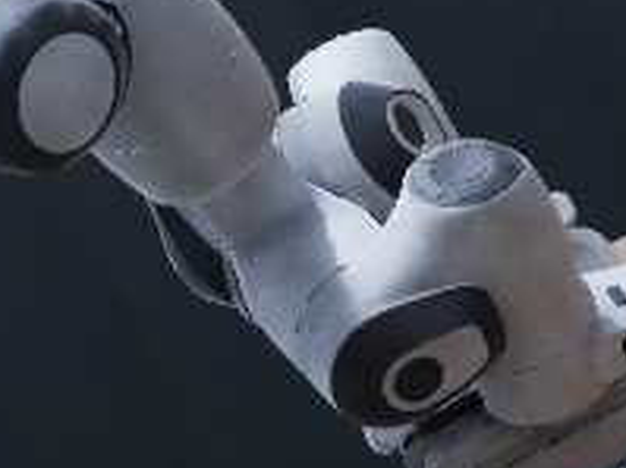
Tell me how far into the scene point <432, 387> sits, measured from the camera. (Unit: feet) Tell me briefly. Somewhere near 11.7ft.
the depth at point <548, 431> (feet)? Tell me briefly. Roughly 12.0ft from the viewpoint.
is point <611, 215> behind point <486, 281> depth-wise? yes
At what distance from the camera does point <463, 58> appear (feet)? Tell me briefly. Maybe 17.6ft.
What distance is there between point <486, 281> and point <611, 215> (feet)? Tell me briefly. Around 6.1ft.
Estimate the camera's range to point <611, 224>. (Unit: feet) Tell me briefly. Close to 17.7ft.
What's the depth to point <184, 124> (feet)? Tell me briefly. Roughly 11.1ft from the viewpoint.
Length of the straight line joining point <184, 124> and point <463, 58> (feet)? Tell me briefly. Estimated: 6.5ft.
